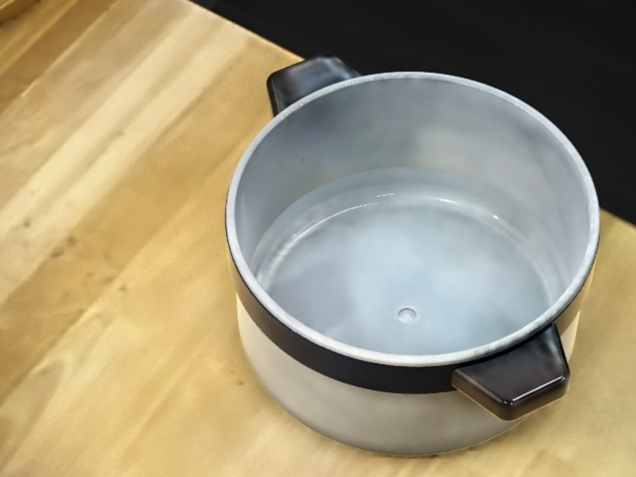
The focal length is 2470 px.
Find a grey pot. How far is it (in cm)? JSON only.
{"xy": [417, 192], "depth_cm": 89.3}
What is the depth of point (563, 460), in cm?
83.0
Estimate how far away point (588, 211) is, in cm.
82.2
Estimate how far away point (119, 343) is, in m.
0.854
